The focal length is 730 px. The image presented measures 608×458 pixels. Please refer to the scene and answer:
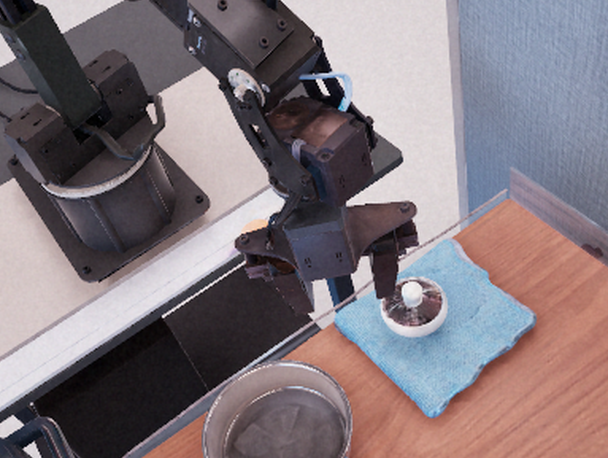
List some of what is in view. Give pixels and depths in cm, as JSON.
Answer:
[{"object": "silver metal pot", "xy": [291, 428], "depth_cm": 48.4}]

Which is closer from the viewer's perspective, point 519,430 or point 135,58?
point 519,430

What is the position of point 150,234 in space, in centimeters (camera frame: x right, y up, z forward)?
(-12.5, -0.5, 59.0)

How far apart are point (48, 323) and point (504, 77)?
48.7cm

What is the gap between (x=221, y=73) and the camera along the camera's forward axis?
324mm

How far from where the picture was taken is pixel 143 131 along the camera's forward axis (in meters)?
0.562

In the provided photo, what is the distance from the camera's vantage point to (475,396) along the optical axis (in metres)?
0.474

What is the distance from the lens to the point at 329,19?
2.093 m

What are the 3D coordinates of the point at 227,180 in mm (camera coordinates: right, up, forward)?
(-69, 43, 655)

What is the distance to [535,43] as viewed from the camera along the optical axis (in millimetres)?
648

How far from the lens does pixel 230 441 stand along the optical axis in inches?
19.14

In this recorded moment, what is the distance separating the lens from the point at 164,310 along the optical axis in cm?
59.0

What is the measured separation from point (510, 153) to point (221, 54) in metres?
0.543

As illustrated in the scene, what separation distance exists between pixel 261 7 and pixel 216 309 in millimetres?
988

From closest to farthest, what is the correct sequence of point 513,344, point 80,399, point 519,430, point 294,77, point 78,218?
point 294,77 < point 519,430 < point 513,344 < point 78,218 < point 80,399

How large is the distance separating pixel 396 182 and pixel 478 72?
2.760 ft

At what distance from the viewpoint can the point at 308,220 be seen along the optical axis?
351 mm

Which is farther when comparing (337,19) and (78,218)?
(337,19)
